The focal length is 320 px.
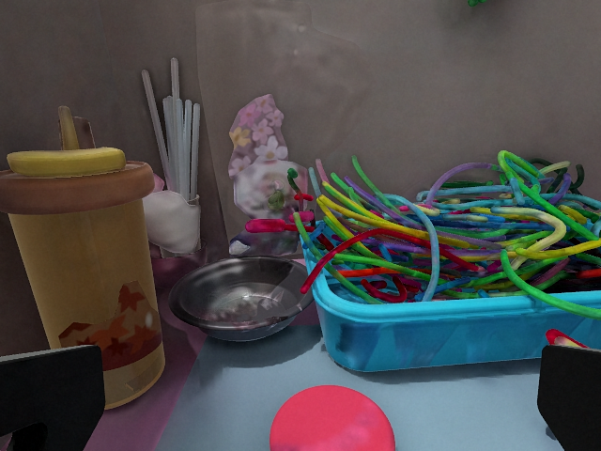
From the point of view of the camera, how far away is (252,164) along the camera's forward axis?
15.85 inches

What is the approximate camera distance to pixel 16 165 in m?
0.178

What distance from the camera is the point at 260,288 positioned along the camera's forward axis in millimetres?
378

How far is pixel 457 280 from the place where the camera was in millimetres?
316

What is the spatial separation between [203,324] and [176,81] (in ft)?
0.964

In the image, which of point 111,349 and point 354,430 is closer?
point 354,430

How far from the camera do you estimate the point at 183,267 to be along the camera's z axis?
0.385 m

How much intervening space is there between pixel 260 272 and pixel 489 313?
237 mm

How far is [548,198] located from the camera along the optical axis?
36.7cm

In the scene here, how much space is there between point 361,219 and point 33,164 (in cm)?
26.9

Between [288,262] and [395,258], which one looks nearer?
[395,258]

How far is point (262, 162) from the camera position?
40.2 cm

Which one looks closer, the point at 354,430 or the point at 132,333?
the point at 354,430

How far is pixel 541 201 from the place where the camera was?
325mm

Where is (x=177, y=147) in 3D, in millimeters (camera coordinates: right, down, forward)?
(-155, -98, 407)

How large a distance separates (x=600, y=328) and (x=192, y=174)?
432mm

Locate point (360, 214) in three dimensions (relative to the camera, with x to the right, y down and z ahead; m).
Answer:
(0.065, -0.012, 0.353)
